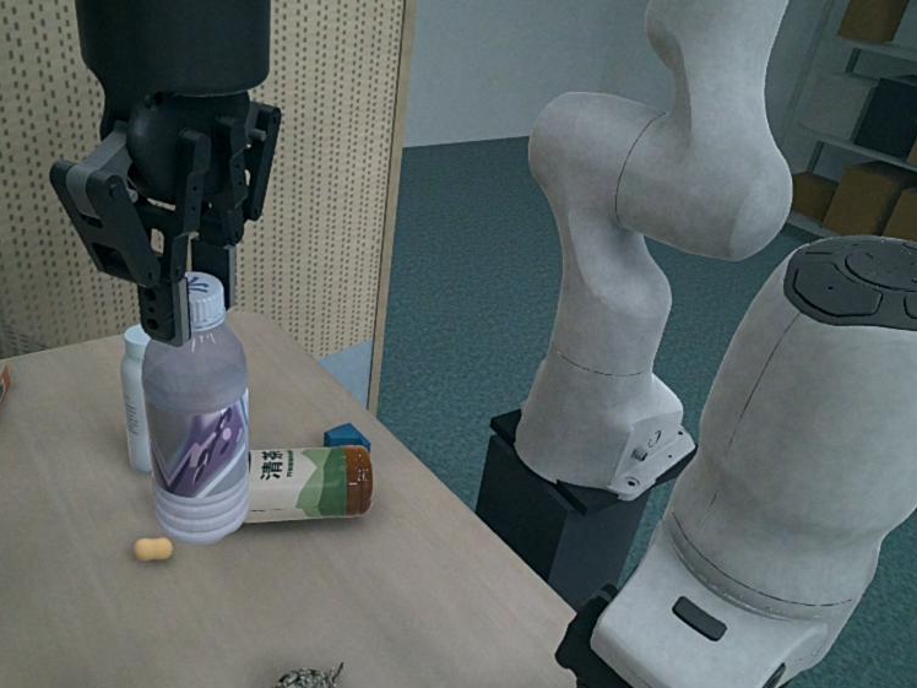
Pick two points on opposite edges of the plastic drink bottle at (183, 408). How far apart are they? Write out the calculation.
True span: about 5.3 cm
Edges: (144, 408), (247, 408)
Apparent span = 247 - 144 = 103 px
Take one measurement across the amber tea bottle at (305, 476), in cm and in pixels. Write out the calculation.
True span: about 6.5 cm
Edges: (304, 448), (308, 518)
Apparent span = sqrt((308 - 304)^2 + (518 - 448)^2) = 70 px
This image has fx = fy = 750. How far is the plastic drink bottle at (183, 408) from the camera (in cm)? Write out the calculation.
Depth = focal length * true span / apparent span = 750 * 5.3 / 103 = 38.6 cm
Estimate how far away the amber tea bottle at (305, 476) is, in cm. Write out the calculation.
Depth = focal length * true span / apparent span = 750 * 6.5 / 70 = 69.6 cm
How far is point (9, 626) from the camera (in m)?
0.591
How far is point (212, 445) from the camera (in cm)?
40.5
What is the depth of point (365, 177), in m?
1.586
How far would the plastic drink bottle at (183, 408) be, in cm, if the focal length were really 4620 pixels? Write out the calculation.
Depth = focal length * true span / apparent span = 4620 * 5.3 / 103 = 237.7 cm
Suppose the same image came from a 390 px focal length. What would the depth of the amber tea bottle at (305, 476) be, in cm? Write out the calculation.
Depth = focal length * true span / apparent span = 390 * 6.5 / 70 = 36.2 cm
